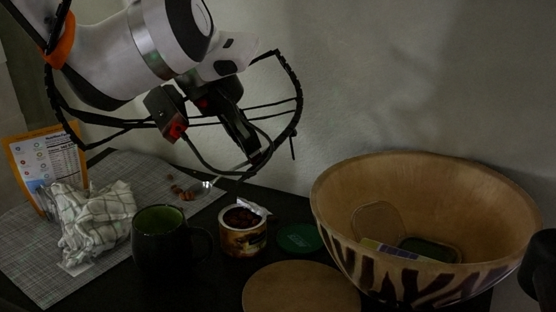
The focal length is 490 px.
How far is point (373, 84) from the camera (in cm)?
82.8
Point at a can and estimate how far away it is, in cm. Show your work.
Position in the image: (244, 244)
Opposite edges: (236, 258), (248, 201)
Apparent span = √((248 − 236)² + (258 − 201)²) = 58 px
Real span ≈ 10.7 cm
Distance from the camera = focal length × real span / apparent span = 490 × 10.7 / 58 = 90.4 cm
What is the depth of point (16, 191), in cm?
120.2
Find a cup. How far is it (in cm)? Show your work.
Position in the image: (160, 258)
Opposite edges: (149, 205), (185, 271)
Apparent span = √((185 − 149)² + (271 − 205)²) = 75 px
Real span ≈ 12.6 cm
Distance from the camera = focal length × real span / apparent span = 490 × 12.6 / 75 = 82.3 cm
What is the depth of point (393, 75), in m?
0.803
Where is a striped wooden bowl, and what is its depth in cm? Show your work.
Position in the image: (460, 191)
Opposite edges: (330, 255), (524, 190)
Apparent span = √((524 − 330)² + (255 − 190)²) = 205 px
Real span ≈ 30.8 cm
Distance from the camera = focal length × real span / apparent span = 490 × 30.8 / 205 = 73.6 cm
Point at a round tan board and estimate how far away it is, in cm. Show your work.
Position in the image: (325, 311)
Opposite edges: (241, 303), (361, 303)
Apparent span = 361 − 241 = 120 px
Real span ≈ 18.2 cm
Distance from the camera = focal length × real span / apparent span = 490 × 18.2 / 120 = 74.3 cm
